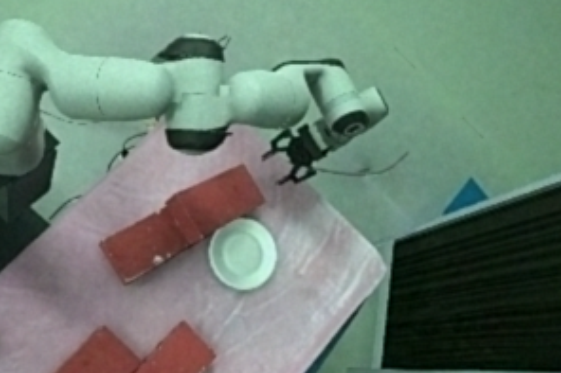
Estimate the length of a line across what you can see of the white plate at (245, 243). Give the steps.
Real size ~ 17.5 cm
Edges: (219, 278), (266, 230)
Size in the image = sqrt((266 - 219)**2 + (278 - 230)**2) = 67 px
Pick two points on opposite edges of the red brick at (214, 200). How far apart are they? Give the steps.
Real size ~ 11.8 cm
Edges: (203, 180), (227, 223)
Size in the image = sqrt((227 - 203)**2 + (223 - 180)**2) = 49 px
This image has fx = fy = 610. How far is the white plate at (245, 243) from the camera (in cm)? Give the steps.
Depth = focal length * real size / size in the image = 610 * 17.5 / 67 = 159.3 cm
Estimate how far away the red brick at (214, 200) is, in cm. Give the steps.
Depth = focal length * real size / size in the image = 610 * 11.8 / 49 = 146.9 cm
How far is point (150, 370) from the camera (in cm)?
132.3
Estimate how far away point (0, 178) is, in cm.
134.5
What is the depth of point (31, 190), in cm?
154.9
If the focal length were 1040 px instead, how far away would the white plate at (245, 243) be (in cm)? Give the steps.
Depth = focal length * real size / size in the image = 1040 * 17.5 / 67 = 271.6 cm
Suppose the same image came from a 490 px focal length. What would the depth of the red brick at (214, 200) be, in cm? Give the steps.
Depth = focal length * real size / size in the image = 490 * 11.8 / 49 = 118.0 cm
